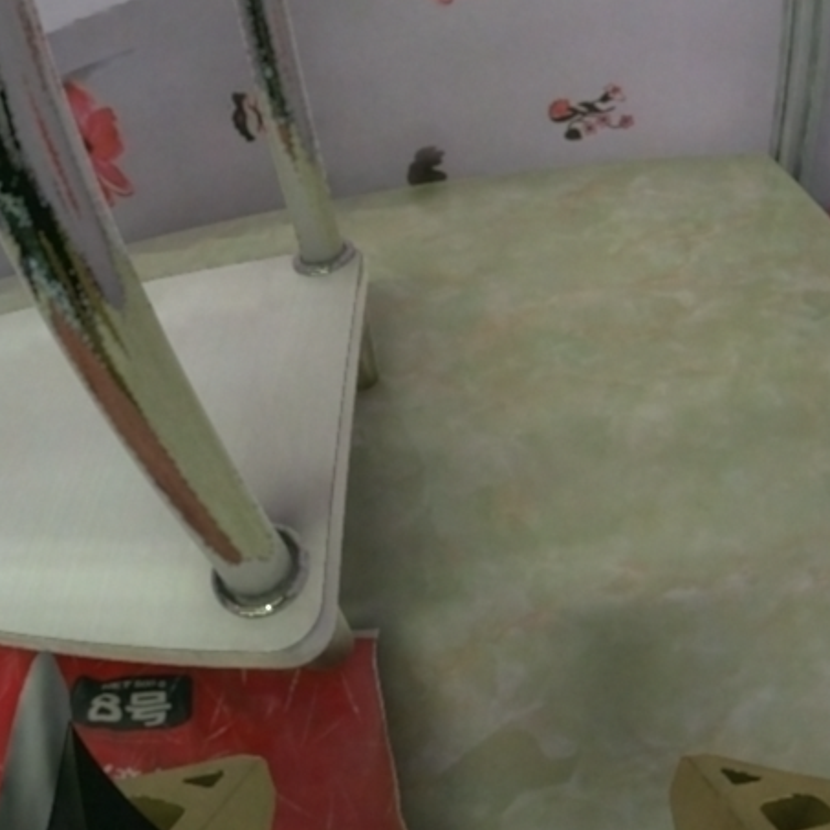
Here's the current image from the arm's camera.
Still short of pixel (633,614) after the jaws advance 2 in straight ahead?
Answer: Yep.
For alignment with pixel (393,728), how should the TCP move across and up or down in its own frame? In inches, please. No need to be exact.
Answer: left by 1, down by 3
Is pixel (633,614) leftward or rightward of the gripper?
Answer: right
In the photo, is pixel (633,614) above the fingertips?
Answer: Yep.
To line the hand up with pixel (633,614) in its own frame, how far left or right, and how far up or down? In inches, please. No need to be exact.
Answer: right by 2, down by 2
